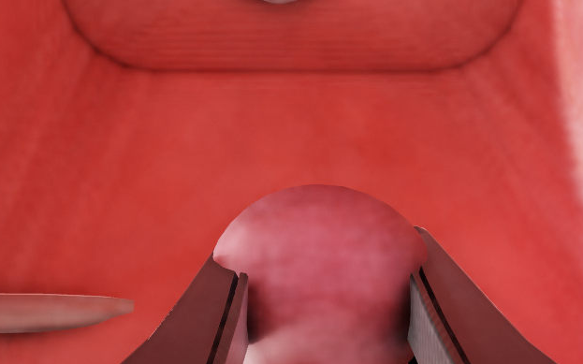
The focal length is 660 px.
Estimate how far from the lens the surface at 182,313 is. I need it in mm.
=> 76 millimetres from the camera.
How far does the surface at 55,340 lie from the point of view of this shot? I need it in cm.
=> 15.0 centimetres from the camera.
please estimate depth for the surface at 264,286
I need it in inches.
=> Around 3.4 inches.
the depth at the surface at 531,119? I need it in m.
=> About 0.198 metres from the camera.
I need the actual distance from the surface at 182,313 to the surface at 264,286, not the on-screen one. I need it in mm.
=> About 13 millimetres apart.
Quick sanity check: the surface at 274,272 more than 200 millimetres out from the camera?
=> No.
